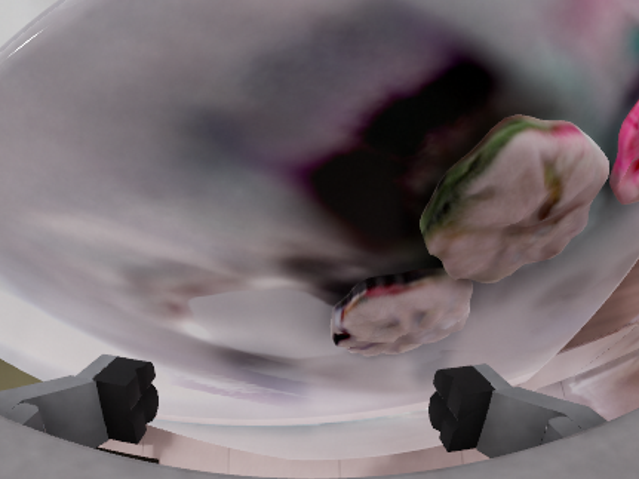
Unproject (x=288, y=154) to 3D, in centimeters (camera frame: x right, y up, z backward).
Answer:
(-0.9, 2.4, -9.7)

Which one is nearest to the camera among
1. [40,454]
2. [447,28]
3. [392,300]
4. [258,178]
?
[40,454]

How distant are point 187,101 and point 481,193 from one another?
83 millimetres

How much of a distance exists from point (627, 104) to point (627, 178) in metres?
0.034

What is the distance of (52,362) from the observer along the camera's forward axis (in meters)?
0.270

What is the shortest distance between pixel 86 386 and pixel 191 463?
1922mm

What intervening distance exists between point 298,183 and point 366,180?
0.069 feet

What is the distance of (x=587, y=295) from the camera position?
0.202 m

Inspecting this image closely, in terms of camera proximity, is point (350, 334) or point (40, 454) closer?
point (40, 454)

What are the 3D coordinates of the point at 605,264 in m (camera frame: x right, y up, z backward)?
(0.180, -0.017, -0.170)

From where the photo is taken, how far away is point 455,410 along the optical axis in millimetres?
73

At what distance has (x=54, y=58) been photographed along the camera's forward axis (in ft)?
0.207

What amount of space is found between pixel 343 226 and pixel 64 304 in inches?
6.54

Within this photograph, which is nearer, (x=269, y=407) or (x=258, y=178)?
(x=258, y=178)

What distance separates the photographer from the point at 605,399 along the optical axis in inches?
46.93

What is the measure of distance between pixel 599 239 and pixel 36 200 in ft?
0.851

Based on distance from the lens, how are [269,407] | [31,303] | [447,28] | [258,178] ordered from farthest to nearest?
[269,407] → [31,303] → [258,178] → [447,28]

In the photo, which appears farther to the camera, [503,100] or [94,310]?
[94,310]

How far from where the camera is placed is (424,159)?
0.101 meters

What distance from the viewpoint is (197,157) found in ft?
0.310

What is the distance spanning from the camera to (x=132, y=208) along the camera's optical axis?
0.354 feet

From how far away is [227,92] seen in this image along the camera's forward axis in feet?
0.261

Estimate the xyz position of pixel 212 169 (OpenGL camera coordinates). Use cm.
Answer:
(-3.1, 2.1, -9.9)
